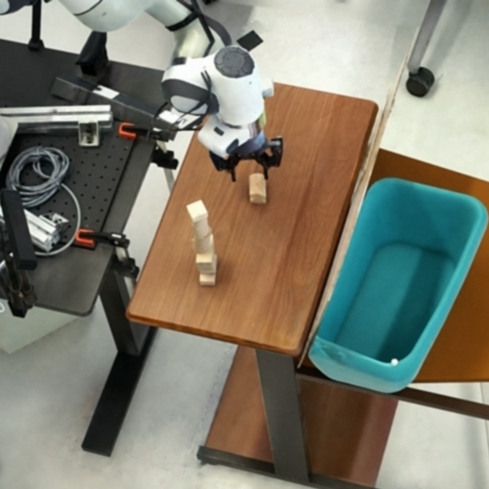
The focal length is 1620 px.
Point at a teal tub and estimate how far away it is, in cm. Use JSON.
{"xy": [371, 346], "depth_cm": 316.3}
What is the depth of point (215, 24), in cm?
290.9
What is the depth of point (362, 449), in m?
3.682
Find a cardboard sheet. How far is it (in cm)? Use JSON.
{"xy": [342, 243], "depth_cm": 313.3}
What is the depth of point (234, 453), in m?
3.694
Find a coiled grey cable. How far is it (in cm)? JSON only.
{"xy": [18, 163], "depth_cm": 328.5}
